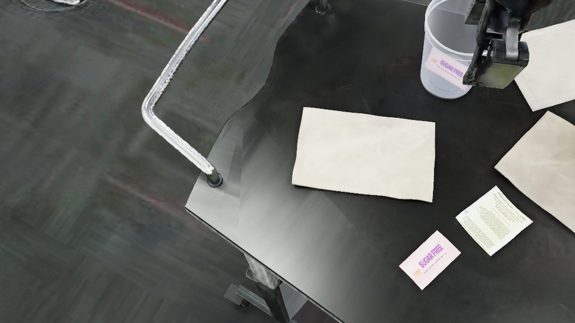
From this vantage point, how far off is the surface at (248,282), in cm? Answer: 158.4
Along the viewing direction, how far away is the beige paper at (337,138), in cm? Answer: 66.0
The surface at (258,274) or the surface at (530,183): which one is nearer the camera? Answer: surface at (530,183)
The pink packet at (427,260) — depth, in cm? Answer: 59.2
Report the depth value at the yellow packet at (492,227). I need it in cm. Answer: 60.1
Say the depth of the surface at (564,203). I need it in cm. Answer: 61.0
